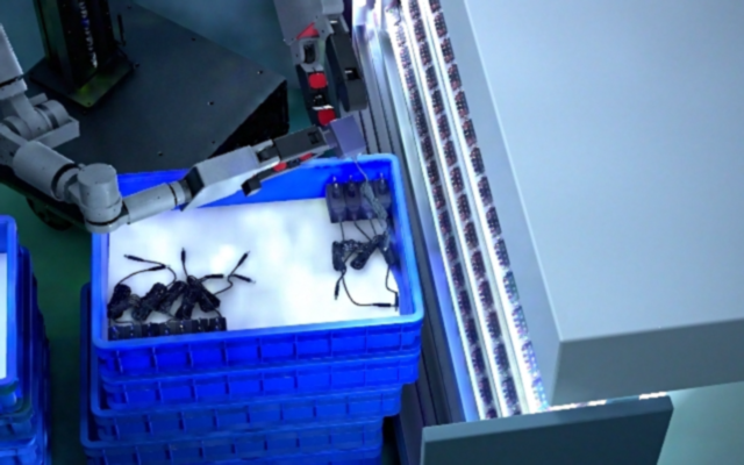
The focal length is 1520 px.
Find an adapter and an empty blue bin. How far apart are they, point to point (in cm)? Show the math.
Adapter: at (347, 145), depth ≈ 281.1 cm
Empty blue bin: at (7, 244), depth ≈ 316.2 cm
Offset across the image ≈ 73.7 cm
Depth offset = 316.2 - 281.1 = 35.1 cm
Distance = √(offset across the image² + depth offset²) = √(73.7² + 35.1²) = 81.6 cm
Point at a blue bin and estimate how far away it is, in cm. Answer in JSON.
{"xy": [163, 347], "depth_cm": 289.9}
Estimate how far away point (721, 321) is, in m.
1.59
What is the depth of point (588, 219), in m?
1.67
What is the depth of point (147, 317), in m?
3.02
